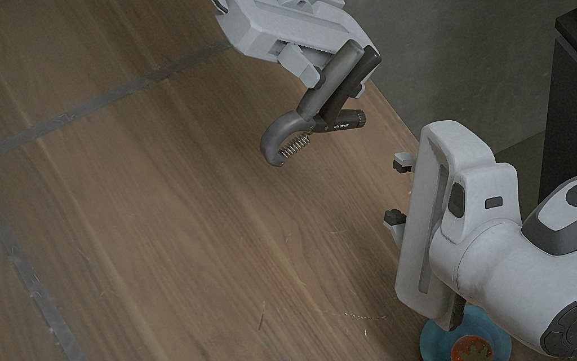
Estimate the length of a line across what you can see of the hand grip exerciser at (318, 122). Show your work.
Real span: about 15.6 cm
Opposite edges: (278, 166), (380, 56)
Span in pixels = sqrt((380 - 278)^2 + (166 - 56)^2) = 150 px
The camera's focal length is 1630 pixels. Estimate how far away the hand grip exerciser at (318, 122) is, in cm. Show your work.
Depth = focal length * real span / span in pixels = 1630 * 15.6 / 150 = 169.5 cm
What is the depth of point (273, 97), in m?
2.00
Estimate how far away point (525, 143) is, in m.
3.02
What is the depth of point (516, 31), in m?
2.76
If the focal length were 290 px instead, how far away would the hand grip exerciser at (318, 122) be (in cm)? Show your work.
Depth = focal length * real span / span in pixels = 290 * 15.6 / 150 = 30.2 cm
